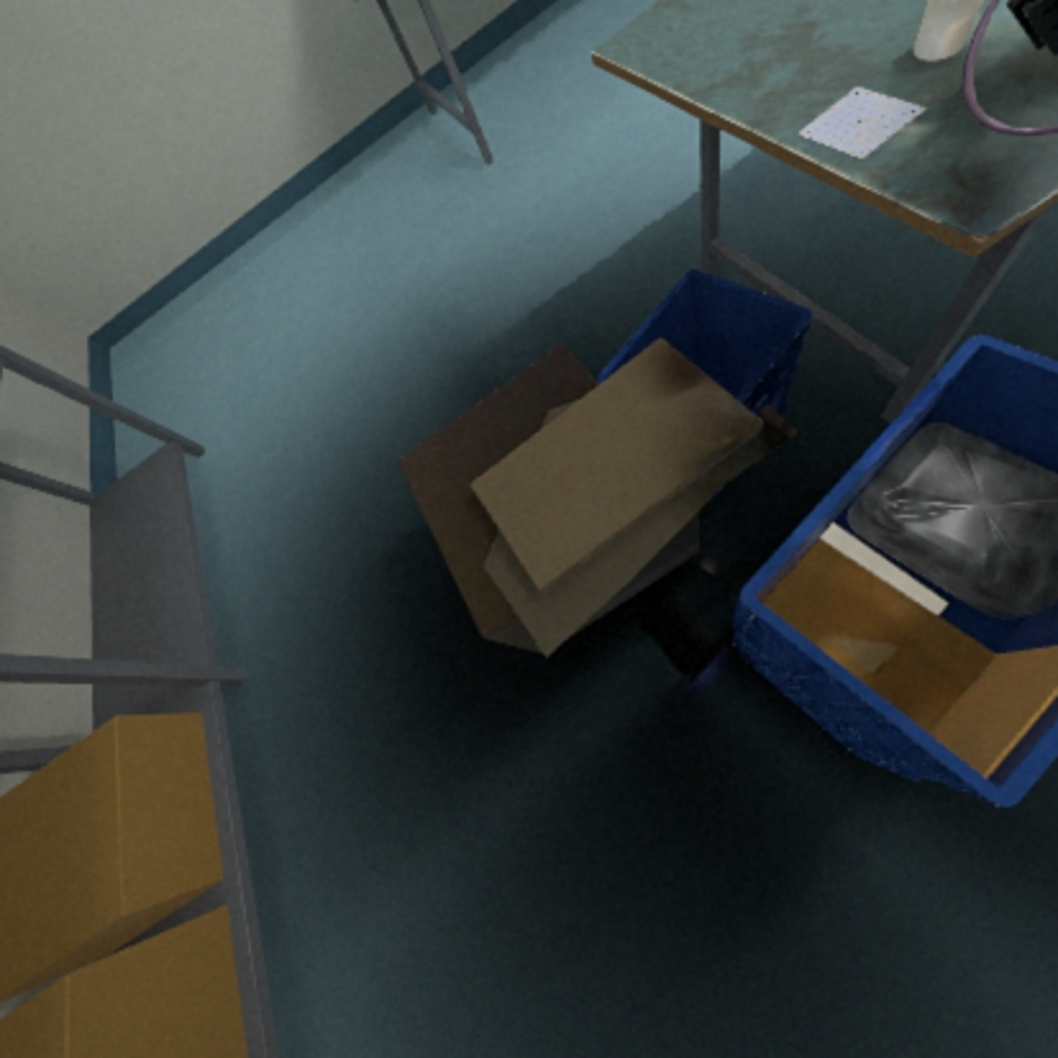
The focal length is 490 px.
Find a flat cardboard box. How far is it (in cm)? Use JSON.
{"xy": [631, 464], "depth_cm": 88.9}
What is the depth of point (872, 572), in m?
0.799
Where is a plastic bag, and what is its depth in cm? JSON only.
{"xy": [984, 521], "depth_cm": 71.7}
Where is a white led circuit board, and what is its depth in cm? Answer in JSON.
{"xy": [859, 144], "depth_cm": 63.8}
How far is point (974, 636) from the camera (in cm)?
75.2
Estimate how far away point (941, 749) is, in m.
0.518
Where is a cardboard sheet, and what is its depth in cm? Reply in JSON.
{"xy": [557, 605], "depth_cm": 87.2}
